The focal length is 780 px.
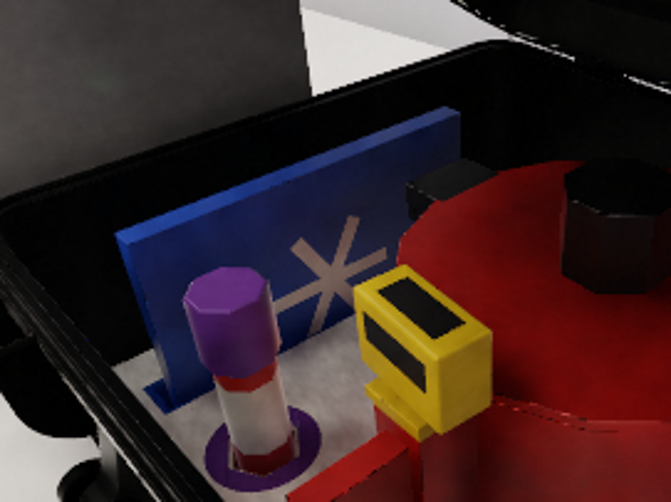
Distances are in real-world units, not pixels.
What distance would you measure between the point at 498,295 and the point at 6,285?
122 mm

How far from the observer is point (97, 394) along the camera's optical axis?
170mm

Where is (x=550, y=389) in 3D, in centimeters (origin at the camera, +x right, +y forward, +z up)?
(4.6, 15.9, -3.0)

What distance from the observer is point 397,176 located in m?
0.266

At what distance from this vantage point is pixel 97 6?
0.857ft

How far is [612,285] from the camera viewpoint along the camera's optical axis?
0.181 metres

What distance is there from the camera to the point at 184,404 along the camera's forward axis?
249mm

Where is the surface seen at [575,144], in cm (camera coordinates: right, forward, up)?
(9.9, 30.7, 4.4)

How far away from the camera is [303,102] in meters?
0.286

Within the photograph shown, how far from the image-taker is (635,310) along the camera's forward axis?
6.96 inches

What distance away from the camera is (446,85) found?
0.317m
